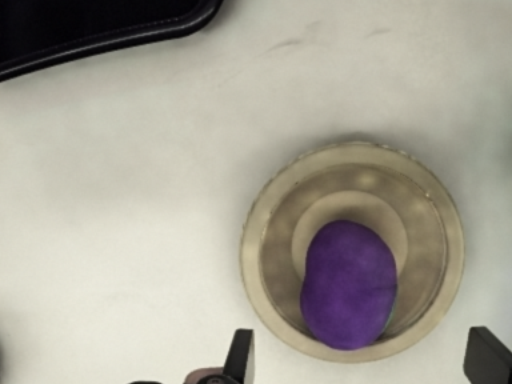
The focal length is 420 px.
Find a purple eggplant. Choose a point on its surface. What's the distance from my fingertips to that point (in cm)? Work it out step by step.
Where the fingertips would meet: pixel (358, 337), depth: about 17.1 cm
Purple eggplant: pixel (355, 292), depth: about 25.5 cm
Forward = object depth - fingertip depth = 25.5 - 17.1 = 8.4 cm
Right of the fingertips: about 1.0 cm
Down from the fingertips: about -0.8 cm
Total distance = sqrt(forward^2 + right^2 + down^2) = sqrt(8.4^2 + 1.0^2 + (-0.8)^2) = 8.5 cm
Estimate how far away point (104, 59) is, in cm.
29.3
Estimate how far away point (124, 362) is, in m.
0.346
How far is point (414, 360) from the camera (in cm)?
33.9
